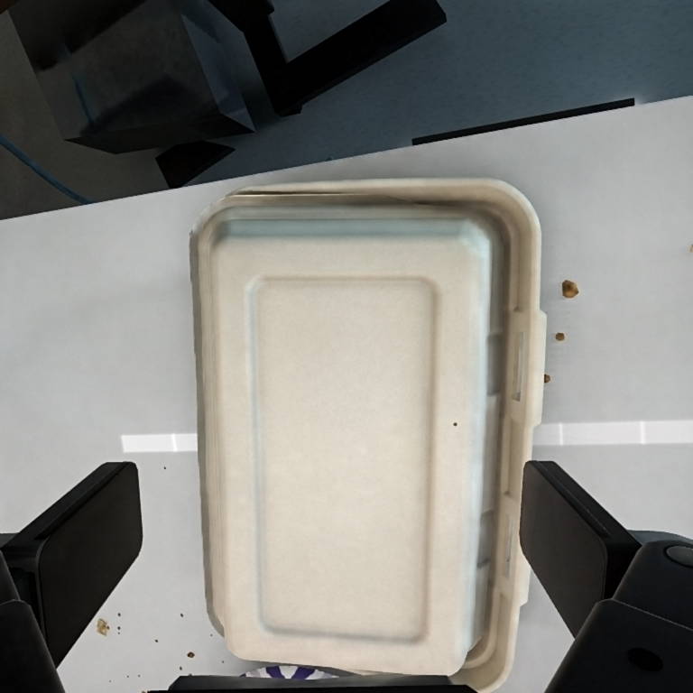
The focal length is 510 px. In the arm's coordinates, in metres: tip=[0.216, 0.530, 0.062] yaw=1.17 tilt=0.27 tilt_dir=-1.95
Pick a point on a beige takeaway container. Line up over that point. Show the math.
Beige takeaway container: at (403, 320)
Spot straight below the gripper: (393, 392)
Error right in the picture ~ 0.004 m
Error up in the picture ~ 0.029 m
Picture right, in the arm's axes = (cos(yaw), sin(yaw)) = (cos(1.17), sin(1.17)) = (0.390, 0.921)
Picture up, in the arm's axes = (-sin(yaw), cos(yaw)) = (-0.921, 0.390)
Move = error right * picture right + error up * picture up = 0.004 * (0.390, 0.921) + 0.029 * (-0.921, 0.390) = (-0.025, 0.015) m
Target = tip + move = (0.216, 0.530) + (-0.025, 0.015) = (0.191, 0.545) m
Distance to move = sqrt((-0.025)**2 + 0.015**2) = 0.029 m
Lined up already (within 0.02 m)? 0.029 >= 0.02, so no
